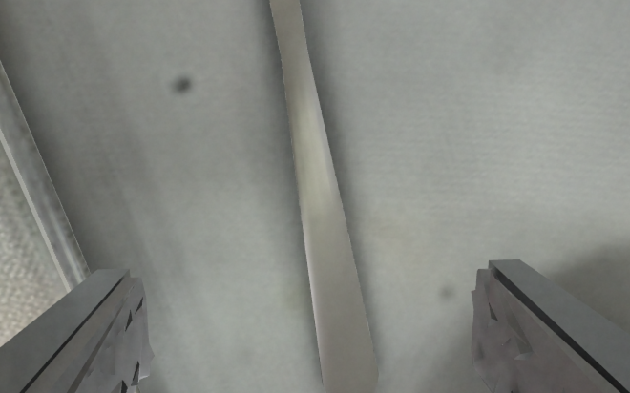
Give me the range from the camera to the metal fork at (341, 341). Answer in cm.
13.5

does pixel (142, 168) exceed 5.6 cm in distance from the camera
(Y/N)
Y.

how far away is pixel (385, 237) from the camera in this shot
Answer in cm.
13.7

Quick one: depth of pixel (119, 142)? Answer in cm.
12.8

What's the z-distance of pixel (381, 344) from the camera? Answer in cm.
14.2

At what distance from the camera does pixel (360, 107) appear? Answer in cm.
13.1

